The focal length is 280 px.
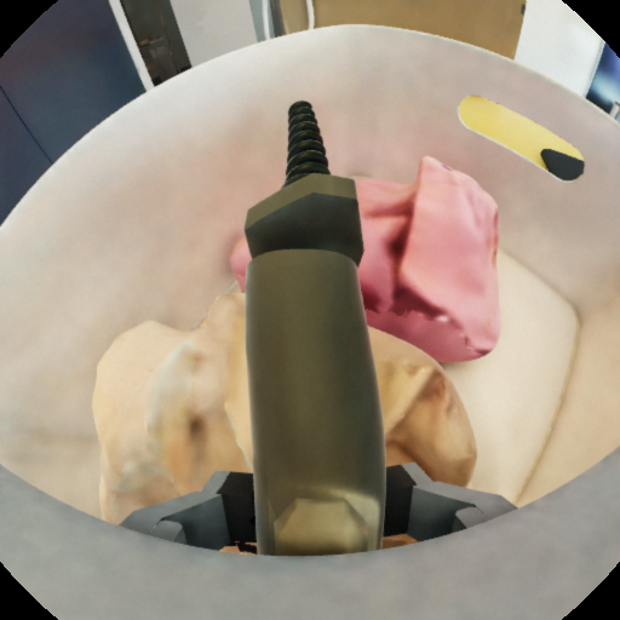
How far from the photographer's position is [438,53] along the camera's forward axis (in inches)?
4.47

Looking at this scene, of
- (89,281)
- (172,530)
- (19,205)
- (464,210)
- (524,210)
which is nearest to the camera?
(172,530)

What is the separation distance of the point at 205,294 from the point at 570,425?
0.934 feet

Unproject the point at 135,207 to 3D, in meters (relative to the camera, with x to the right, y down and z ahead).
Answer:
(-0.088, -0.052, 0.113)

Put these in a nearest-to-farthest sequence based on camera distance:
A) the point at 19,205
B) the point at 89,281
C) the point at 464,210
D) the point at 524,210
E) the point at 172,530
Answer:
the point at 172,530 < the point at 19,205 < the point at 89,281 < the point at 464,210 < the point at 524,210

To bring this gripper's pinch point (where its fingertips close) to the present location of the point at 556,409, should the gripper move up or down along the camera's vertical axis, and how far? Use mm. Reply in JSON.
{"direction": "down", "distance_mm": 19}

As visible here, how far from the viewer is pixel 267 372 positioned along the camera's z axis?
5.6cm

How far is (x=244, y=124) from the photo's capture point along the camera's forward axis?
133mm

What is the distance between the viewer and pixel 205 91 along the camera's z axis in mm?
101

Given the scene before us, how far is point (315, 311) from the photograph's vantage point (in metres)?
0.059

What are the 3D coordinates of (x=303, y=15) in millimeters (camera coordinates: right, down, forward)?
(-10, -447, 244)

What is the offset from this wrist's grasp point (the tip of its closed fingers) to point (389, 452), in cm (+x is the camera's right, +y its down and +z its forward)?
(3.1, 0.0, 2.3)

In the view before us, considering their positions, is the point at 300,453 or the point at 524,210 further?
the point at 524,210

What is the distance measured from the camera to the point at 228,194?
15.9cm

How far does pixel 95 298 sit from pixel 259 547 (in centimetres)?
14.1

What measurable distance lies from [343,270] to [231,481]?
0.066 metres

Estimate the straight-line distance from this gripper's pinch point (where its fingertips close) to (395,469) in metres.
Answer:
0.027

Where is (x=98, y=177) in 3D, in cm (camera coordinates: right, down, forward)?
(-9.4, -5.9, 8.7)

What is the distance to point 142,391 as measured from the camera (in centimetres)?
8.8

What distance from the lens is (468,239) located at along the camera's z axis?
0.130 meters

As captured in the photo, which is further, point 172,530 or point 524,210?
point 524,210

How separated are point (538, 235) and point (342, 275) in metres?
0.213

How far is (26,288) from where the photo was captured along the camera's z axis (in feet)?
0.258

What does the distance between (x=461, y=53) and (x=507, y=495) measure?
29.9 centimetres

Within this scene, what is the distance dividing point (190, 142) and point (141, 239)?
0.190 ft

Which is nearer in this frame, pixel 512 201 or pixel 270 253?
pixel 270 253

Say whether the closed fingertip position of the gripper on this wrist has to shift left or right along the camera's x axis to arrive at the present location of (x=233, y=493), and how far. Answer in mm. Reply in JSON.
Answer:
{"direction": "left", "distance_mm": 23}
